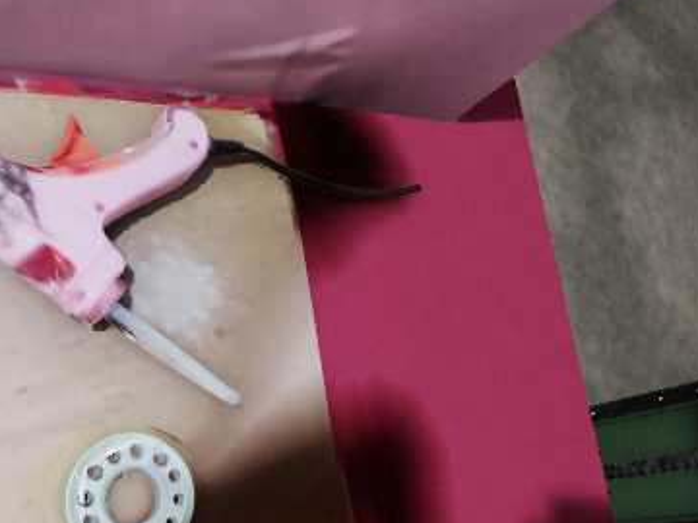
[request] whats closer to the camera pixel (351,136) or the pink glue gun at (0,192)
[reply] pink glue gun at (0,192)
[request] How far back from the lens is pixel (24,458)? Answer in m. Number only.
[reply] 0.296
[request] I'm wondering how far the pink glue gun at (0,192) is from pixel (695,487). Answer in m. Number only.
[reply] 0.677
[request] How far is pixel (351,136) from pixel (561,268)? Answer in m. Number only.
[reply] 1.314
